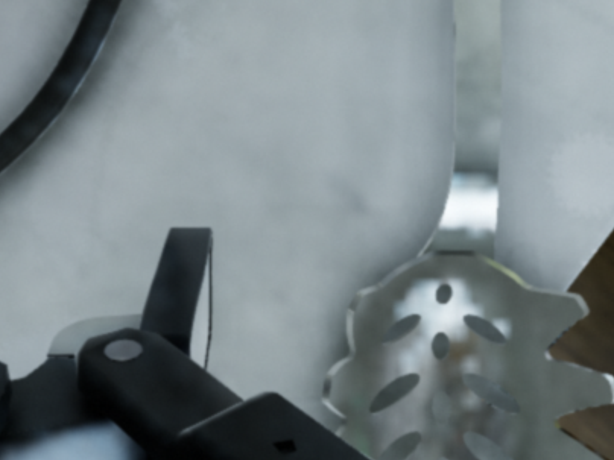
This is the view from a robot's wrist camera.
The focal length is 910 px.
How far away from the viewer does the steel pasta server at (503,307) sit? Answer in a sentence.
The estimated depth of the steel pasta server at (503,307) from the camera is 20.4 centimetres.
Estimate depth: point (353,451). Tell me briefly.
Looking through the camera, point (353,451) is about 8.9 centimetres away.
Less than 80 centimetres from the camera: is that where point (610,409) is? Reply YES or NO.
NO
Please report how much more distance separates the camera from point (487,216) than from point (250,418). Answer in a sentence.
Relative to the camera, point (487,216) is deeper than point (250,418) by 9.4 centimetres.
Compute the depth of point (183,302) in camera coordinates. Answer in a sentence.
The distance between the camera and point (183,302) comes out to 12.8 centimetres.
